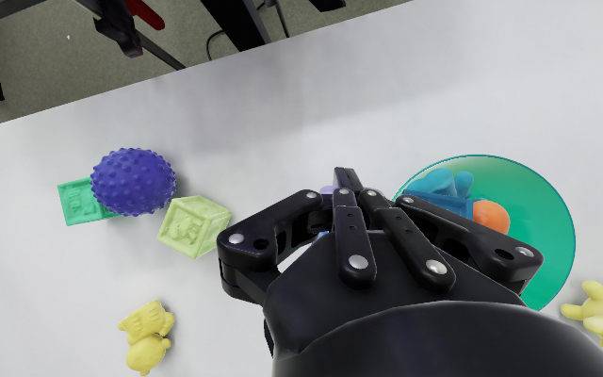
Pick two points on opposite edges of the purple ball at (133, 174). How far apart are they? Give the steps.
Real span ~ 7.9 cm
Opposite edges: (133, 148), (133, 216)
Span in pixels = 216 - 148 = 68 px
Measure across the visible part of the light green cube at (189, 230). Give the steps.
Real span ~ 7.6 cm
Opposite edges: (179, 252), (206, 198)
Span in pixels = sqrt((206 - 179)**2 + (252 - 198)**2) = 60 px
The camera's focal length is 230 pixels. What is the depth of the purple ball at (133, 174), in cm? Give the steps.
Distance = focal length * real span / span in pixels = 230 * 7.9 / 68 = 26.7 cm
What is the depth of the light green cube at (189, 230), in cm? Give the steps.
Distance = focal length * real span / span in pixels = 230 * 7.6 / 60 = 29.1 cm
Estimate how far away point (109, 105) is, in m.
0.34
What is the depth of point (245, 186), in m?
0.31
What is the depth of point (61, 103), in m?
1.08
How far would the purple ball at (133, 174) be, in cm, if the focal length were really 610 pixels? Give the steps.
Distance = focal length * real span / span in pixels = 610 * 7.9 / 68 = 70.9 cm
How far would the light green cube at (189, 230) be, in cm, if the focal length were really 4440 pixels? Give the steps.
Distance = focal length * real span / span in pixels = 4440 * 7.6 / 60 = 562.4 cm
